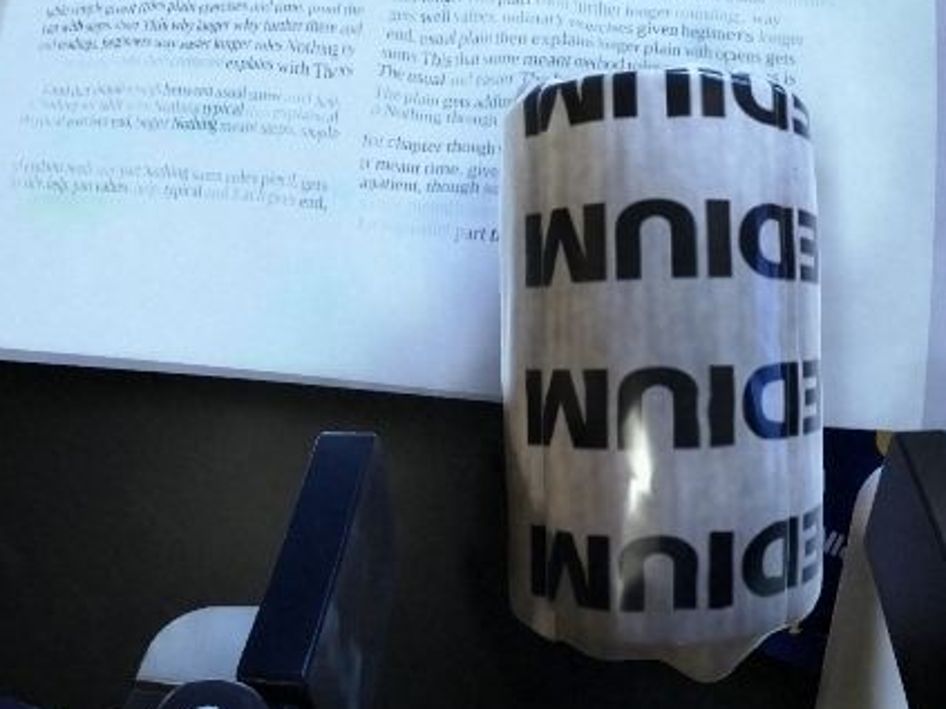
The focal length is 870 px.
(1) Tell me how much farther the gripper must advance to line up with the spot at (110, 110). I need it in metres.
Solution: 0.078 m in the pointing direction.
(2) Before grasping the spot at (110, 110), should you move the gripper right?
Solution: nope
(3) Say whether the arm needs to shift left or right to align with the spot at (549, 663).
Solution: It's left for the spot at (549, 663).
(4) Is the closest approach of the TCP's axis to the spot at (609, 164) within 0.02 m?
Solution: nope
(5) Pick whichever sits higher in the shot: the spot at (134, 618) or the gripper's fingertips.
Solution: The gripper's fingertips are higher in the shot.
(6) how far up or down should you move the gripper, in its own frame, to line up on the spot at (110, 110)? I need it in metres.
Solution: It's 0.026 m up.
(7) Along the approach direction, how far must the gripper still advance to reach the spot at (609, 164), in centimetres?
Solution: Approx. 2.1 cm.
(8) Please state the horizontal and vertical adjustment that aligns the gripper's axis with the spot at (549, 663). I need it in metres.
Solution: It's 0.014 m left and 0.065 m down.
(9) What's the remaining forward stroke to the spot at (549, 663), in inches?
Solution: 0.6 in forward.
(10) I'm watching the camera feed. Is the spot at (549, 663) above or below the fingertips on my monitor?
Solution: The spot at (549, 663) appears below the fingertips in the photo.
